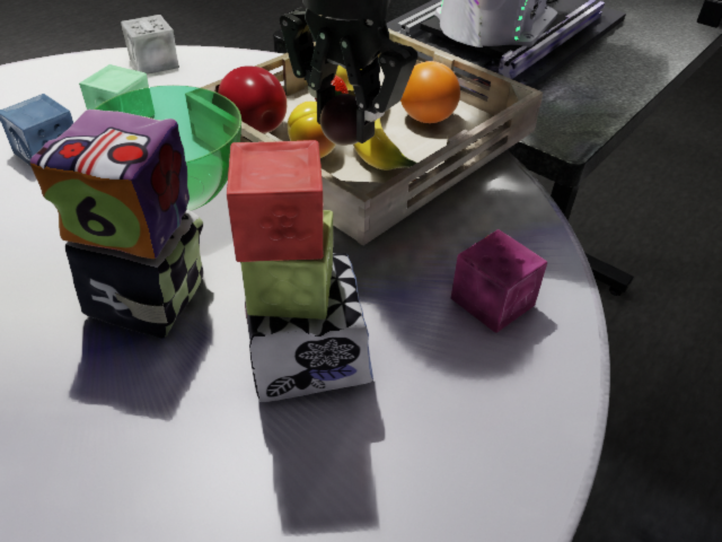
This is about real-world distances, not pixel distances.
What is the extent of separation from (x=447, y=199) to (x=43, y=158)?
1.285 ft

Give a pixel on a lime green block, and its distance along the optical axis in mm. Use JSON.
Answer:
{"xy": [272, 295], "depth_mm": 426}

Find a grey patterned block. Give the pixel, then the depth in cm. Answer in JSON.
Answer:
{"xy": [151, 49], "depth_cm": 84.4}

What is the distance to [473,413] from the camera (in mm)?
483

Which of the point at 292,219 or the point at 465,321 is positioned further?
the point at 465,321

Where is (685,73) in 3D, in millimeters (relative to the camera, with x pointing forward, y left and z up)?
(1091, -553, 336)

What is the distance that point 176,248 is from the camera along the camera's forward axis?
0.505 meters

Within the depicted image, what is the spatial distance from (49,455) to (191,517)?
116 mm

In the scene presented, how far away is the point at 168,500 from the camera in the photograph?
0.428 metres

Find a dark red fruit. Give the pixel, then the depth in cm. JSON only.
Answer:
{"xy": [340, 125], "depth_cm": 60.7}

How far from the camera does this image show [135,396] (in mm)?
487

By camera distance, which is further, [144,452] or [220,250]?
[220,250]

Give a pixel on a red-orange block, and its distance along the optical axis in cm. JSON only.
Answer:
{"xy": [279, 191], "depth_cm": 36.4}

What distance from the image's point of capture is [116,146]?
442mm

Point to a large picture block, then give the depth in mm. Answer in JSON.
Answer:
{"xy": [103, 162], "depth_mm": 430}

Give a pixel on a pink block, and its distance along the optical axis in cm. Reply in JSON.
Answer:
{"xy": [489, 274], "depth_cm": 51.7}

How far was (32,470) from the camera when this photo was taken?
44.1cm

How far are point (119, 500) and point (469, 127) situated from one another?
0.564 m

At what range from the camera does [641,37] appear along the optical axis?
115.7cm

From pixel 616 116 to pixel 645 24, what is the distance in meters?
0.374

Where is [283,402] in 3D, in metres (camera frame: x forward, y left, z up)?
(0.487, 0.059, -0.100)

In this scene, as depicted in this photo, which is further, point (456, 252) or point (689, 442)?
point (689, 442)

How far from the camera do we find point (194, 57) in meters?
0.905
